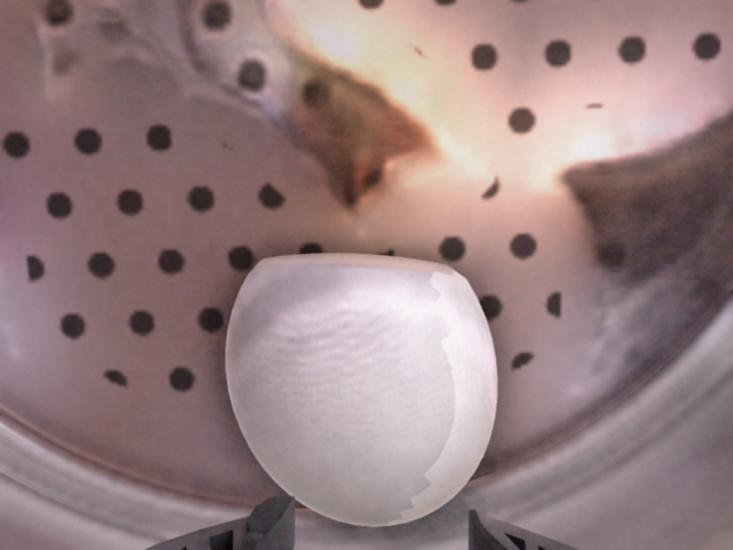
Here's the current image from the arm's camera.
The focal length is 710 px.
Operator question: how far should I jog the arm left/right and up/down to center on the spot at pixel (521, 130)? 5 centimetres right / 8 centimetres up
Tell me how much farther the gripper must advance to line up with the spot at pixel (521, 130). 11 centimetres
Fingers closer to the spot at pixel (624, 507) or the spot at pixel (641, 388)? the spot at pixel (624, 507)
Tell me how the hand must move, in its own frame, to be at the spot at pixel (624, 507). 7 centimetres right / 3 centimetres down / 8 centimetres forward
